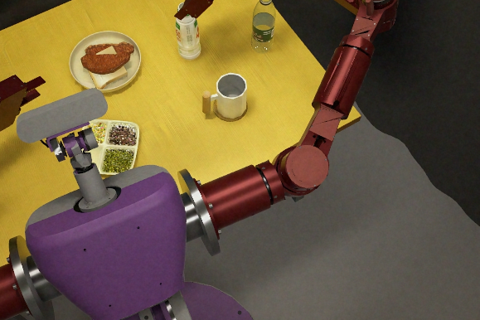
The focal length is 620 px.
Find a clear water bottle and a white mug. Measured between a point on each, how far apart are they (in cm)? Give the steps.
Clear water bottle: at (260, 28), depth ≈ 170.8 cm
White mug: at (231, 101), depth ≈ 163.2 cm
Difference across the image ≈ 22.4 cm
Depth difference = 170.8 − 163.2 = 7.6 cm
Straight-line distance = √(difference across the image² + depth difference²) = √(22.4² + 7.6²) = 23.7 cm
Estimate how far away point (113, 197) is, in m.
1.102
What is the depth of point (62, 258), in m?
1.045
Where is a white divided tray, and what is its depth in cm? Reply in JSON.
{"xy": [97, 156], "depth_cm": 167.3}
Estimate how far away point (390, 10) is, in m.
1.197
